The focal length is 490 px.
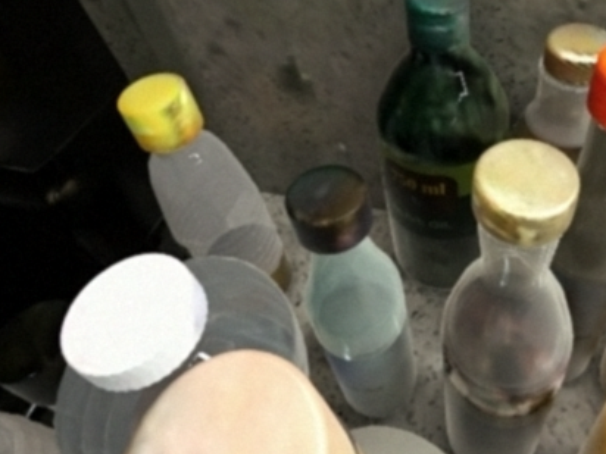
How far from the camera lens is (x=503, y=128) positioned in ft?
0.85

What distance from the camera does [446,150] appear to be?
0.841 ft

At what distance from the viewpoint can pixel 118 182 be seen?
1.188 ft

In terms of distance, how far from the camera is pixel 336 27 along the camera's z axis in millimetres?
290

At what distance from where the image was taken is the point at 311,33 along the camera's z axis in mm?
302

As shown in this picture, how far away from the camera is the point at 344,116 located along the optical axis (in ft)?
1.17

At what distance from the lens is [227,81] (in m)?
0.37

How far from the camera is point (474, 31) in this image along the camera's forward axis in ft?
0.83

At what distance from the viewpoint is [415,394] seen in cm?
35.3

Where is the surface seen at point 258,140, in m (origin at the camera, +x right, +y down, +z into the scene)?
(-0.030, -0.078, 0.419)
